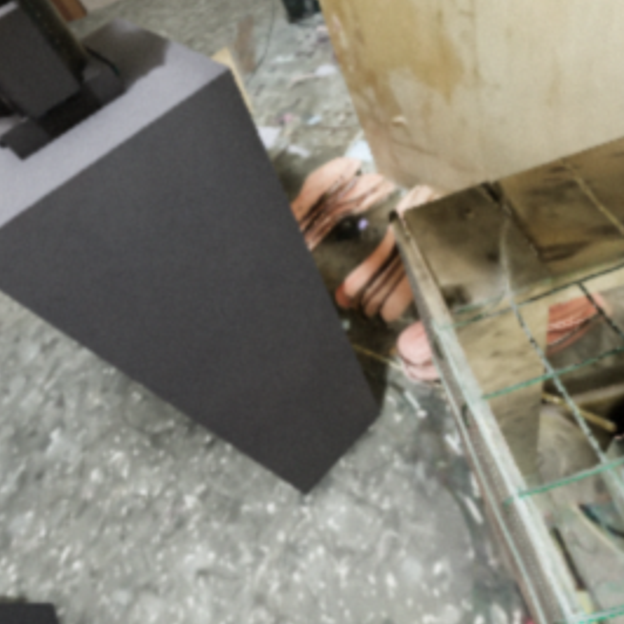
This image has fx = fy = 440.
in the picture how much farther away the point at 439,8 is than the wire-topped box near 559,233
0.247 m.
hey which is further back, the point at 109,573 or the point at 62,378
The point at 62,378.
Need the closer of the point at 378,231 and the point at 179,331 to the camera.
The point at 179,331.
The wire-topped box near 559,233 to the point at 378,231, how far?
0.636 m.
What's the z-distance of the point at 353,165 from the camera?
0.799 m.
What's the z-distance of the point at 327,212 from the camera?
0.790 m.
